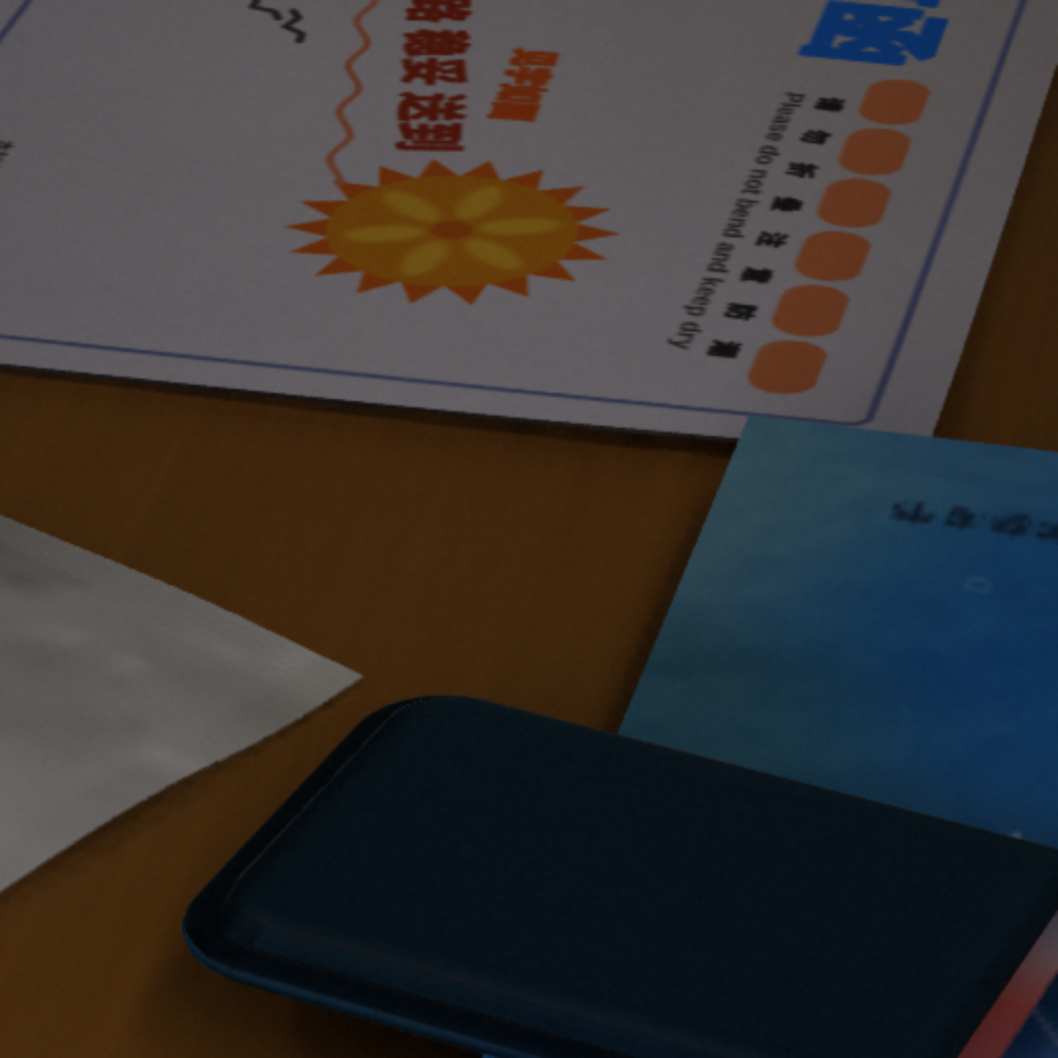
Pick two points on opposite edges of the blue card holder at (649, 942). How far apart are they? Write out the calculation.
Actual size ≈ 9.0 cm
Edge pixels: (263, 824), (1023, 1023)
Size in pixels = sqrt((1023 - 263)^2 + (1023 - 824)^2) = 786 px
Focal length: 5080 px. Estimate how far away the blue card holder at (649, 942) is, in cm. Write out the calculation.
Depth = focal length * actual size / size in pixels = 5080 * 9.0 / 786 = 58.2 cm
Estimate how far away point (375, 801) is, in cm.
58.3
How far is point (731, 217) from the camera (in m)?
0.754
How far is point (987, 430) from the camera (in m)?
0.704
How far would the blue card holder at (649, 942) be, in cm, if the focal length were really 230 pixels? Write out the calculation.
Depth = focal length * actual size / size in pixels = 230 * 9.0 / 786 = 2.6 cm
